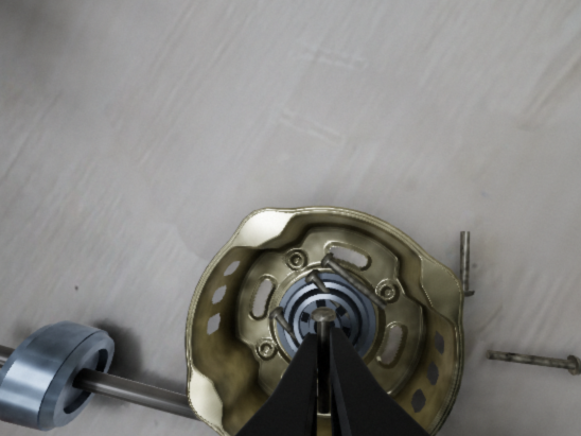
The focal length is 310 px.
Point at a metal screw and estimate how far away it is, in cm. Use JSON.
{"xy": [322, 333], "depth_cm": 9.1}
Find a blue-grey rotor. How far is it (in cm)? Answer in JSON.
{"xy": [38, 368], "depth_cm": 10.8}
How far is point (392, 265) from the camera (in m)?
0.132
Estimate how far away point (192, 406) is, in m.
0.107
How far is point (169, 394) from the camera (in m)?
0.128
